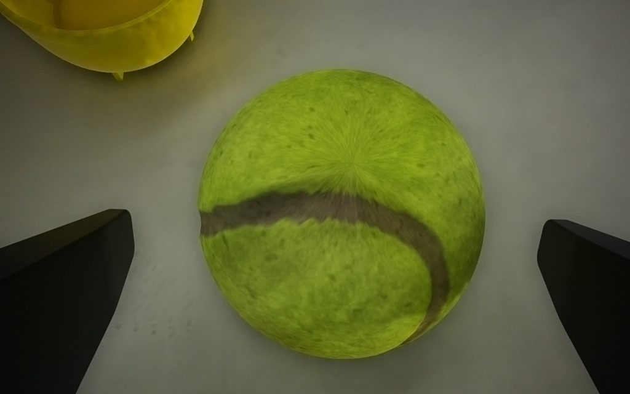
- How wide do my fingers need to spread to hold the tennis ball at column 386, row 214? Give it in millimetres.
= 55
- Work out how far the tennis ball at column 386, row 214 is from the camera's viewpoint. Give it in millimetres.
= 89
